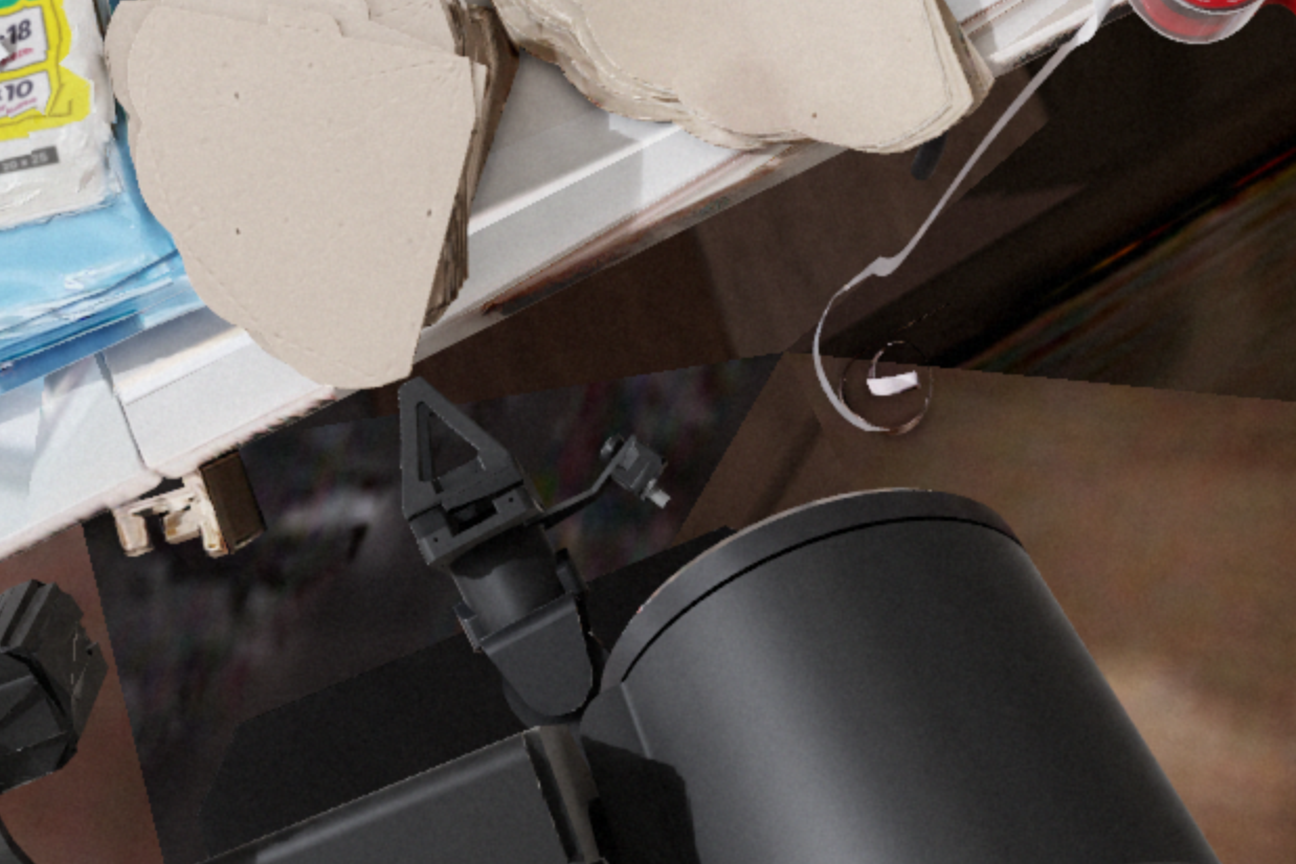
To pick up the beige cardboard sheet near column 317, row 168, how wide is it across in centimeters? No need to be exact. Return JSON. -> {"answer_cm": 20}
Estimate depth: the beige cardboard sheet near column 317, row 168. Use centimeters. No need to be exact. Return JSON. -> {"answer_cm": 96}
